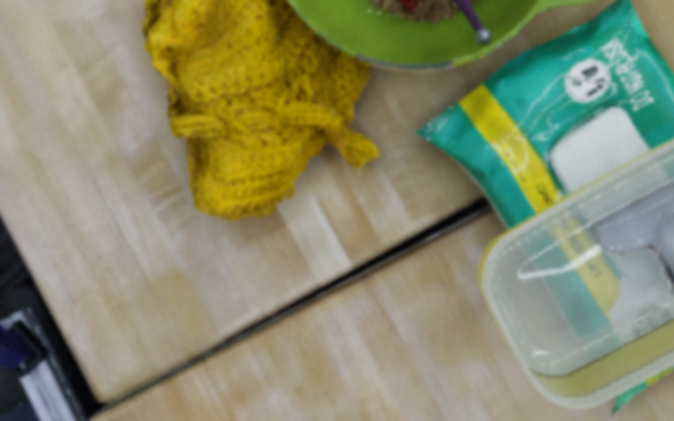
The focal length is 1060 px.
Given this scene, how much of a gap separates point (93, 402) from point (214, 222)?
22.5 cm

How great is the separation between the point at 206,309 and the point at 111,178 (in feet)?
0.377

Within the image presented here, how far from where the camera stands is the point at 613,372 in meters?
0.646

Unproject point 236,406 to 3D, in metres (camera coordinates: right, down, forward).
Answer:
(-0.071, 0.138, 0.762)

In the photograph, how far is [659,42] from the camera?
0.730 metres

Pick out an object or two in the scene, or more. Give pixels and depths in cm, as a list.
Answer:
- grey t-shaped utensil [671, 218]: 66.3 cm

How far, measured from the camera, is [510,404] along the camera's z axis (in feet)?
2.450

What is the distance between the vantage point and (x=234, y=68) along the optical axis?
66.6 centimetres

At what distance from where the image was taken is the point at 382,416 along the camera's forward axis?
754mm

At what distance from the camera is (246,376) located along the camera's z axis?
76.0 cm

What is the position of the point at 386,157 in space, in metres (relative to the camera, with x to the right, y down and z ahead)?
(0.035, -0.038, 0.747)

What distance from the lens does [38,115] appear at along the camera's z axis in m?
0.763

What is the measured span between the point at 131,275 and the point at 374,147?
0.643 ft

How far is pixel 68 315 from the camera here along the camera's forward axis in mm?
767

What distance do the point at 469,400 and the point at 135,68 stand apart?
0.334 metres
